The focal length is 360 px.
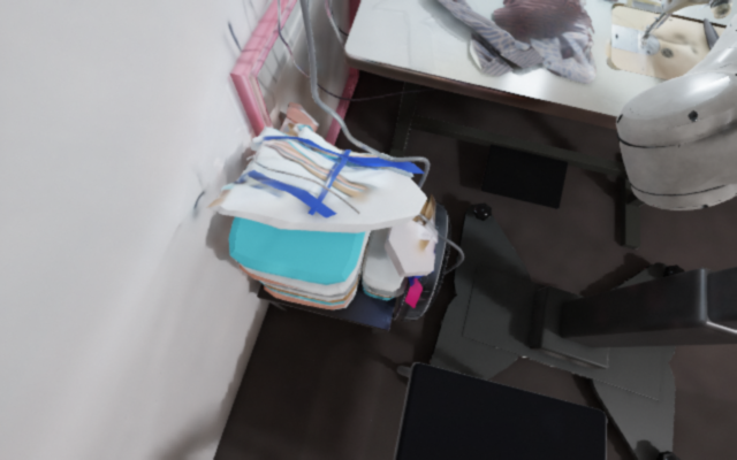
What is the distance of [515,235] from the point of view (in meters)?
1.371

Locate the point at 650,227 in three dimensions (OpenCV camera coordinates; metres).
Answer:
(1.112, -0.011, 1.406)

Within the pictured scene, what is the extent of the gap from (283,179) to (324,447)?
927 mm

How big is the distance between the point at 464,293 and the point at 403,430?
606 mm

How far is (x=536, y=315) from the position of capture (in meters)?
1.196

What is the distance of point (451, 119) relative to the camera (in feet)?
5.042

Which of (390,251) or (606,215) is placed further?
(606,215)

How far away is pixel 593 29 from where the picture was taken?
0.696 metres

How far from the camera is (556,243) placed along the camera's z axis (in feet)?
4.485

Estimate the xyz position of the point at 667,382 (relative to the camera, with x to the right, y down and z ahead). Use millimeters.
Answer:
(979, 500, 1167)

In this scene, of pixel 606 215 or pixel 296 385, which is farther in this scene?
pixel 606 215

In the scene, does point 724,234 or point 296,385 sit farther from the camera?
point 724,234

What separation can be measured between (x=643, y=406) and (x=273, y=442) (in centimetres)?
117.9

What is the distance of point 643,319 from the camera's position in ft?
2.619

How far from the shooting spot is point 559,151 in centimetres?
135.1

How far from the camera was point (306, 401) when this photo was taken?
1149 millimetres

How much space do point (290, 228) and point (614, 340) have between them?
921 millimetres
